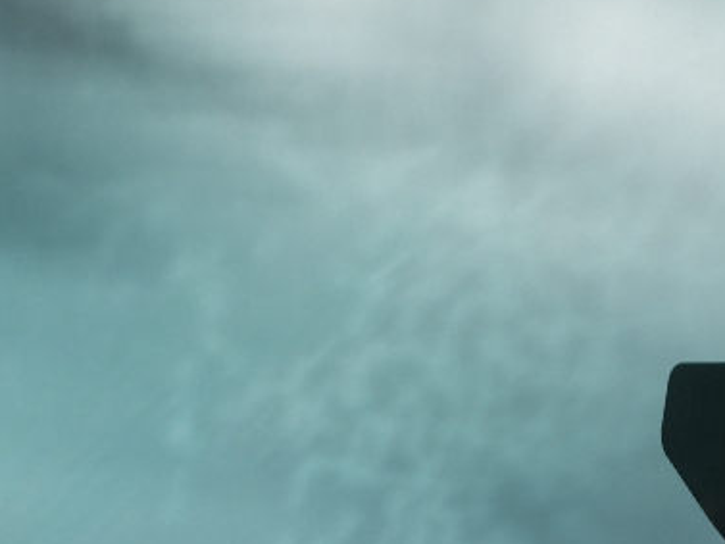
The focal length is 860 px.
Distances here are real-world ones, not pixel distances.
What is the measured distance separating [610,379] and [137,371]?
0.12 metres

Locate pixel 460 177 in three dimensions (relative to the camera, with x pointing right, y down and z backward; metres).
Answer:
(0.022, -0.021, -0.199)

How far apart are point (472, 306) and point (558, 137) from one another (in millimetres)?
44

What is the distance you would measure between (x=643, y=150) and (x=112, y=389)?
13.8 cm

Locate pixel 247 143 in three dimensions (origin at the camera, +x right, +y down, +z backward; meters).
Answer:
(-0.026, -0.028, -0.191)

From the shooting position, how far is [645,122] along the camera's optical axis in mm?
198

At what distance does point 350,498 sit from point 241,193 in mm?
92

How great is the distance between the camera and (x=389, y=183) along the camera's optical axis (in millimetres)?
198

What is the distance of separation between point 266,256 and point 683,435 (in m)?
0.12

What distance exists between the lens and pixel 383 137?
0.19m

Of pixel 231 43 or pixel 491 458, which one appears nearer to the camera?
pixel 231 43

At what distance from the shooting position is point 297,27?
0.18 m

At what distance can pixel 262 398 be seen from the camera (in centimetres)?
21.8

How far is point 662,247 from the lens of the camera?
0.691ft

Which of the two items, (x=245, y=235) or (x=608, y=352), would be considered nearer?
(x=245, y=235)

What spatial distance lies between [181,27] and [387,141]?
50mm

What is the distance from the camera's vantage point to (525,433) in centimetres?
22.9

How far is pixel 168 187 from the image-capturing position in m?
0.19

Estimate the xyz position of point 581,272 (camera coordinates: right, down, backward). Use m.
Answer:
(0.051, 0.000, -0.211)

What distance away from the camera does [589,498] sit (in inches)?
9.45
